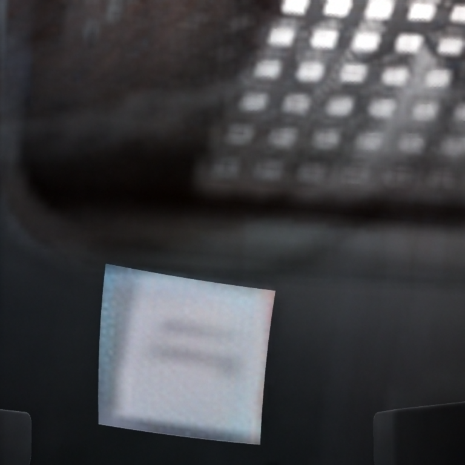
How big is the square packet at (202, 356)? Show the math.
Actual size: about 4.9 cm
Opposite edges: (99, 345), (265, 363)
Size in the image = sqrt((265 - 99)^2 + (363 - 345)^2) = 167 px
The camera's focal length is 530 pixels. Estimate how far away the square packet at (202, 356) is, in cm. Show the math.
Distance = focal length * actual size / size in the image = 530 * 4.9 / 167 = 15.6 cm
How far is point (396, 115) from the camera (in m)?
0.160
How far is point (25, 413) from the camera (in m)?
0.105
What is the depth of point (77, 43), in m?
0.158
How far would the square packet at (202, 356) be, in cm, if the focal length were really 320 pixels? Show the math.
Distance = focal length * actual size / size in the image = 320 * 4.9 / 167 = 9.4 cm
